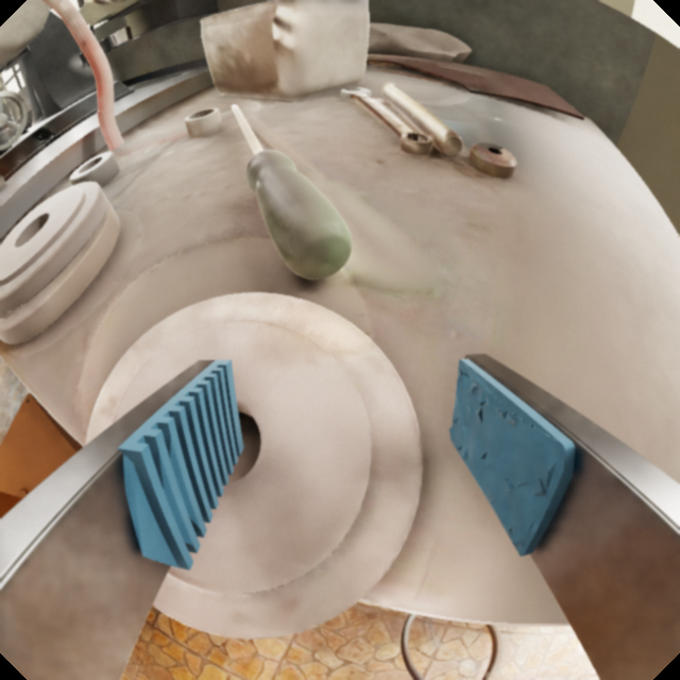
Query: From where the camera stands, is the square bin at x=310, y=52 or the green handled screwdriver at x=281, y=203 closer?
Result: green handled screwdriver
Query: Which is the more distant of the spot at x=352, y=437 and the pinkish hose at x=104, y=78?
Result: pinkish hose at x=104, y=78
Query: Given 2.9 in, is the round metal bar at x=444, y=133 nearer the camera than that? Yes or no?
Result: No
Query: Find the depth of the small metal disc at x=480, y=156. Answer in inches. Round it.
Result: 6
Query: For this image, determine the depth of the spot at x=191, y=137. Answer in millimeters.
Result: 212
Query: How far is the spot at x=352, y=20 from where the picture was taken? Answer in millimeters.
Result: 205
